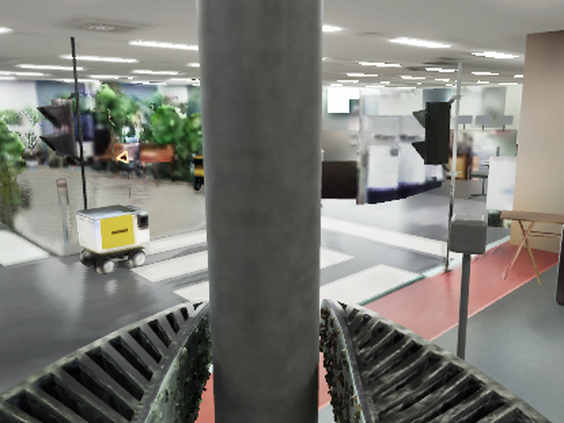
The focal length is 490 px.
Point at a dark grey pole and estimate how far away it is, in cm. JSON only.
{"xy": [262, 42], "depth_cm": 6.4}
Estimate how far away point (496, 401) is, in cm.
7.1
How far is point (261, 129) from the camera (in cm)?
6.6
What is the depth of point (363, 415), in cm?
6.5
